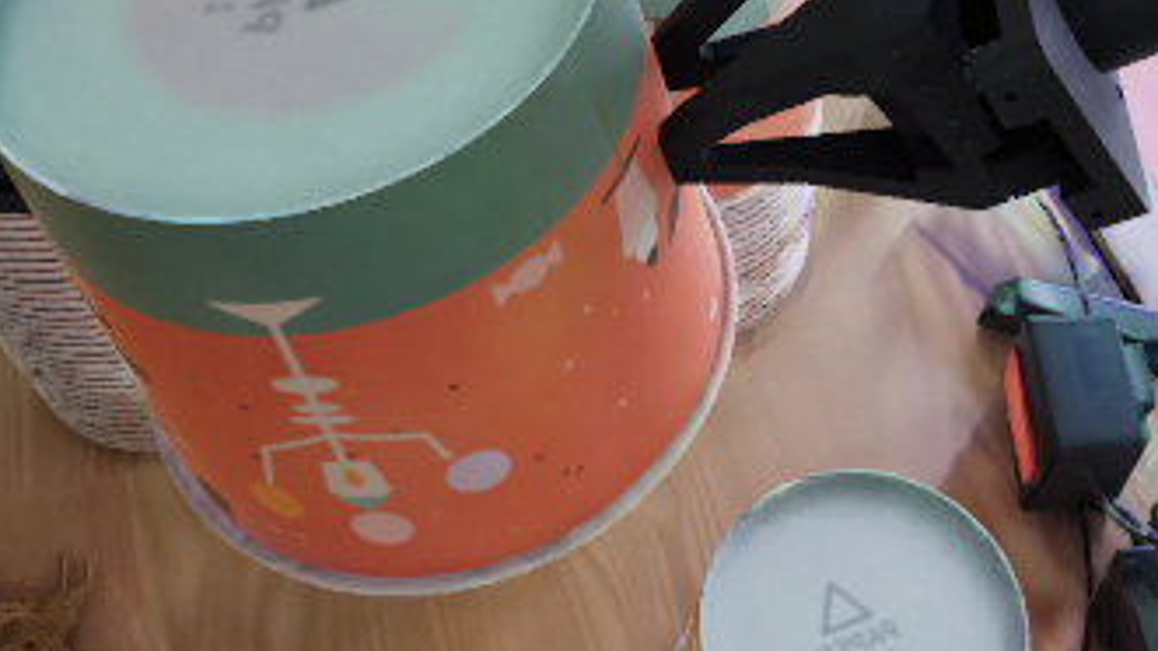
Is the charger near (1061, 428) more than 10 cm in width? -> no
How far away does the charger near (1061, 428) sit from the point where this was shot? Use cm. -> 65.0 cm
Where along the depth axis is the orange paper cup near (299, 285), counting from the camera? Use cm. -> 24.3 cm
